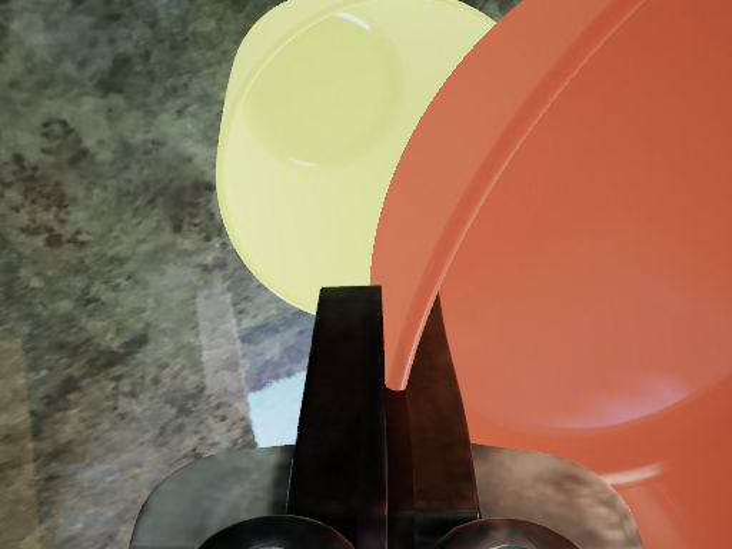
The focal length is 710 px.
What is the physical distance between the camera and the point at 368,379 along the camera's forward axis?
64 millimetres

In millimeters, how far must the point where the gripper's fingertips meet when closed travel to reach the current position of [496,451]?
29

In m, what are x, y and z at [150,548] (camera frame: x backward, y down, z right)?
(-0.051, 0.020, -0.015)

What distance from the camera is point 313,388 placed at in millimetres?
63

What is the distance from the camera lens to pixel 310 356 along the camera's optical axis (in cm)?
6.8

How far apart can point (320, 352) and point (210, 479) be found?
0.055 feet

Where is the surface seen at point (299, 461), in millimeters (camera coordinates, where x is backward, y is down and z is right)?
(-55, 14, -5)

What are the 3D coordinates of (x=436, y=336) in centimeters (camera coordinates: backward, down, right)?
(-7.1, 0.6, 0.7)

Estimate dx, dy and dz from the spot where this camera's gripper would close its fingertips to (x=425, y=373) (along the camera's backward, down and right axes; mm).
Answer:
(22, -1, 4)

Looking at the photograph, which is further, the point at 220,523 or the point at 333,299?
the point at 333,299

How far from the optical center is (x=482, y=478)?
0.06 meters

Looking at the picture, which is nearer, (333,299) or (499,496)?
(499,496)

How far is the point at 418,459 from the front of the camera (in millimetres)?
55

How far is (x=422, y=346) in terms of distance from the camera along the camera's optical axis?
0.227ft

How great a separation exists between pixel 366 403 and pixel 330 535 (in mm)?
18

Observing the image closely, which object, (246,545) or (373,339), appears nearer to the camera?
(246,545)

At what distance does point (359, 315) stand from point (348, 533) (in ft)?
0.09

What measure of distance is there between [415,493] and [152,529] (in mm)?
19

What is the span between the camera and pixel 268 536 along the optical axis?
4.5 cm

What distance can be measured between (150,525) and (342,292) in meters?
0.03

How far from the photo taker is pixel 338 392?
63 millimetres

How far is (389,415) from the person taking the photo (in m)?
0.06

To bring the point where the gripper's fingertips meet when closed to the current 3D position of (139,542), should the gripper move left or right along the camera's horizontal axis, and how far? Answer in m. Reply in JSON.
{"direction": "left", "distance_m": 0.018}
